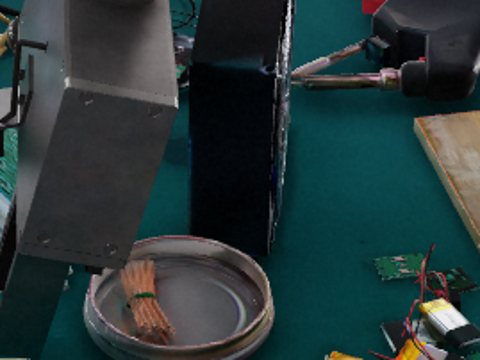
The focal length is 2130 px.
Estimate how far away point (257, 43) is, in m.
1.031
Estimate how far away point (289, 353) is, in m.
1.021
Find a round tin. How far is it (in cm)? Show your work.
Location: (223, 291)
Opposite edges: (83, 305), (272, 305)
Size in pixels = 272 - 83 = 189 px
Real size ≈ 9.0 cm
Depth = focal length × real size / size in pixels = 2130 × 9.0 / 189 = 101.4 cm
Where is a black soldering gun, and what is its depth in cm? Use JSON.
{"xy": [418, 22], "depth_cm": 122.2}
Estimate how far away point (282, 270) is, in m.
1.073
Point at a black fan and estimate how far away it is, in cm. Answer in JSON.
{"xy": [248, 163], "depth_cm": 104.5}
